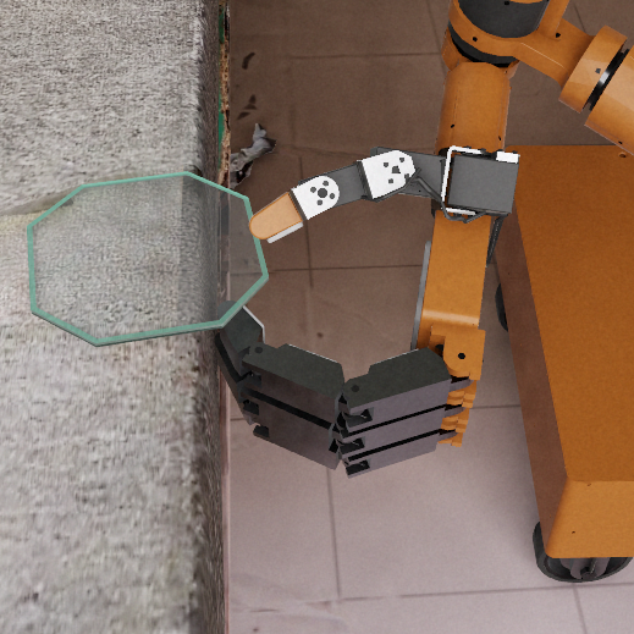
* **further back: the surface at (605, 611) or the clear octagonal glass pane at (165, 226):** surface at (605, 611)
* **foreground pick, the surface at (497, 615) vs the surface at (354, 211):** surface at (497, 615)
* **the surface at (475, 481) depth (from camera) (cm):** 152
